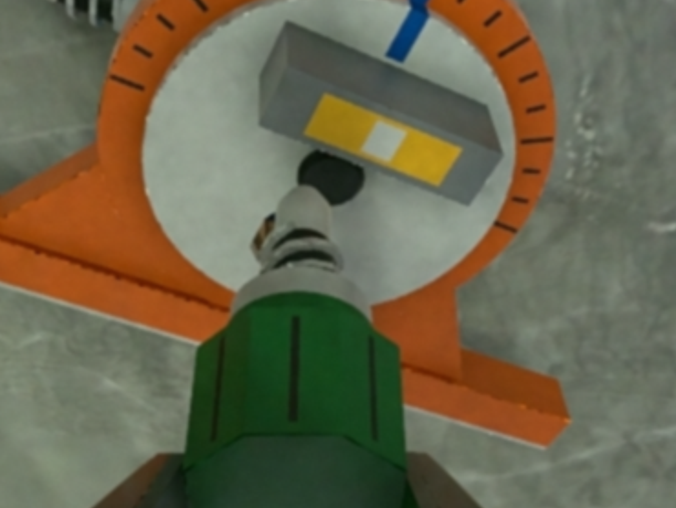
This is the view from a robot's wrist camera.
The distance from the camera to the green fastener at x=302, y=340 is 135mm.
The segment joining the green fastener at x=302, y=340 and the spot at x=534, y=349 has a length of 192mm.
Measured from the camera, the closer of the plate at x=424, y=201 and the spot at x=83, y=444 is the plate at x=424, y=201.
The scene depth at the spot at x=534, y=349 is 314mm.
